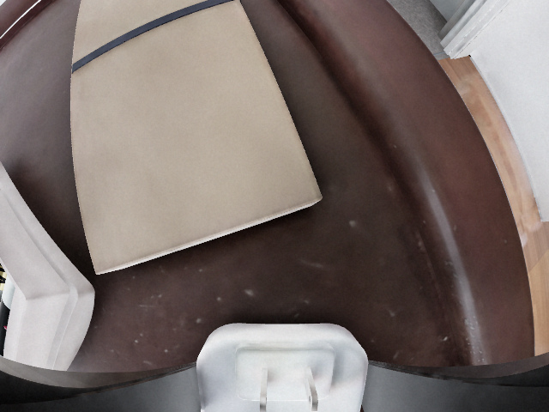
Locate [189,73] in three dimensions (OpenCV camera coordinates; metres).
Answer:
(-0.029, -0.046, 0.079)

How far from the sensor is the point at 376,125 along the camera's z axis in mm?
92

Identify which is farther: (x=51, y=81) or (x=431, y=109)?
(x=51, y=81)

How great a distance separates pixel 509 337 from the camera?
0.069 metres

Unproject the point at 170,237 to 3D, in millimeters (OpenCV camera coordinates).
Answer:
(-31, 9, 74)

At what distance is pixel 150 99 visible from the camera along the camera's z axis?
0.255 feet

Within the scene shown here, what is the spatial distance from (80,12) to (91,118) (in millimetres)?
79

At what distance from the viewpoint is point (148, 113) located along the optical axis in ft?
0.254

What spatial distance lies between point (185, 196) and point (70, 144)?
84 millimetres

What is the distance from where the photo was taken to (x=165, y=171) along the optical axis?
7.6 cm

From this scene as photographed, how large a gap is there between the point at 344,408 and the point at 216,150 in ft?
0.322

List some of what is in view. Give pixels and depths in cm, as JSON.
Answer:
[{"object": "brown notebook", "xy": [164, 75], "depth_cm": 7.9}]

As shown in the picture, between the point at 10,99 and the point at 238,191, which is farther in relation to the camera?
the point at 10,99

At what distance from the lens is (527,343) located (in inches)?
2.56

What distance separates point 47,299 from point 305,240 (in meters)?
0.099

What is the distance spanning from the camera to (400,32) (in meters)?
0.077

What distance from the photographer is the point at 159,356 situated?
91 millimetres
